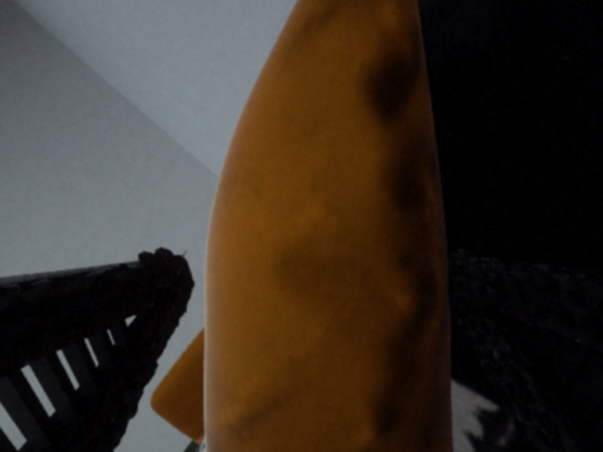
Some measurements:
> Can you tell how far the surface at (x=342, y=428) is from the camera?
0.083 meters
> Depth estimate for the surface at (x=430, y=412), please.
0.092 meters
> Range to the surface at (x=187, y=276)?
0.080 meters
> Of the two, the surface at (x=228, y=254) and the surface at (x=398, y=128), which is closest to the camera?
the surface at (x=398, y=128)
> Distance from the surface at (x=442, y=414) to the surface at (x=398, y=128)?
0.125 meters
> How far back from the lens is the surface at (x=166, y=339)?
0.070 meters
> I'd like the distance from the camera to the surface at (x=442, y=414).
0.099 meters
